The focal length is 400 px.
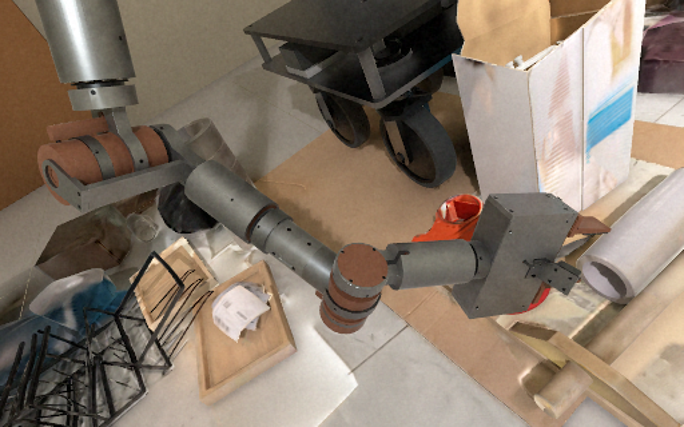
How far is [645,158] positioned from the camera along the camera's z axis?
0.708 m

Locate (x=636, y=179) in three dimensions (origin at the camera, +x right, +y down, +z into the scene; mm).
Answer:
(491, -57, 662)

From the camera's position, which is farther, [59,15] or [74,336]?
[74,336]

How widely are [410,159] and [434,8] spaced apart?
0.293 m

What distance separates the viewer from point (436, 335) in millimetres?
614

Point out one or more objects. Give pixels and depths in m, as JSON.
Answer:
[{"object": "white label", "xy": [231, 318], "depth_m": 0.743}]

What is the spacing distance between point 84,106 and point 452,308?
564mm

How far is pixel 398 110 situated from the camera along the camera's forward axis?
0.729 m

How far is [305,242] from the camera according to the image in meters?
0.431

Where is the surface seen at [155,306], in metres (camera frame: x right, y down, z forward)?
(-0.426, 0.212, 0.908)

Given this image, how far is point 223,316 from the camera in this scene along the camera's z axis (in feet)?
2.444

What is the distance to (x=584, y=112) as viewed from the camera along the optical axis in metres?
0.543

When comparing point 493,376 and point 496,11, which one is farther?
point 496,11

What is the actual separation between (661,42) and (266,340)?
3.182 feet

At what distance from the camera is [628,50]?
52.1 cm

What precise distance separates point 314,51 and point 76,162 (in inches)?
20.40

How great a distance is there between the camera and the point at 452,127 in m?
1.006

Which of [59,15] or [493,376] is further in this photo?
[493,376]
